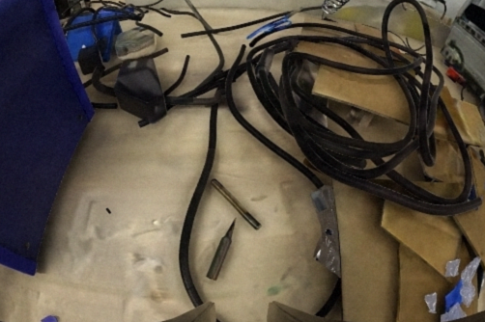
| the slim metal cylinder z-depth | 15.5 cm |
| the power adapter offset from gripper (L/R) | 7.8 cm to the left |
| wrist frame vert delta from the gripper's centerline to the loose black cable at (202, 180) | 2.1 cm up |
| fingers to the loose black cable at (202, 180) forward along the tool axis | 8.7 cm |
| jaw tip to point (99, 260) distance | 10.3 cm |
| the loose black cable at (202, 180) L/R of the gripper | Left |
| end effector tip to point (306, 255) distance | 7.6 cm |
